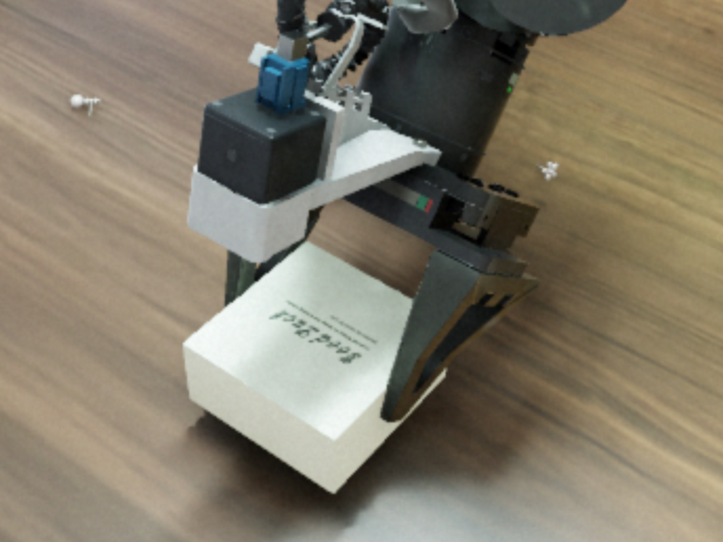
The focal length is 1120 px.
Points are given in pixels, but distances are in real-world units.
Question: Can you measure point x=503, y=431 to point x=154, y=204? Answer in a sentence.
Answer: The vector from point x=503, y=431 to point x=154, y=204 has a length of 21.8cm.

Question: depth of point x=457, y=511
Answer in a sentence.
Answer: Measured from the camera, point x=457, y=511 is 45.4cm away.

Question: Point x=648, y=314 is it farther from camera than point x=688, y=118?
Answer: no

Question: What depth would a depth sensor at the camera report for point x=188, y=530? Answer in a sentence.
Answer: Looking through the camera, point x=188, y=530 is about 44.5cm away.

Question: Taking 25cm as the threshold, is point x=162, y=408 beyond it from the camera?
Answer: yes

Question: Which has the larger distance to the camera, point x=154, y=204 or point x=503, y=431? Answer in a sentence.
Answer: Given point x=154, y=204 and point x=503, y=431, the farther one from the lens is point x=154, y=204.

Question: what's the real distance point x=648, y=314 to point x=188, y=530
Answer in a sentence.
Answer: The vector from point x=648, y=314 to point x=188, y=530 has a length of 24.0cm.

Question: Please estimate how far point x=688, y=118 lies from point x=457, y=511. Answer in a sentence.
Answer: Between point x=688, y=118 and point x=457, y=511, the distance is 30.3cm.

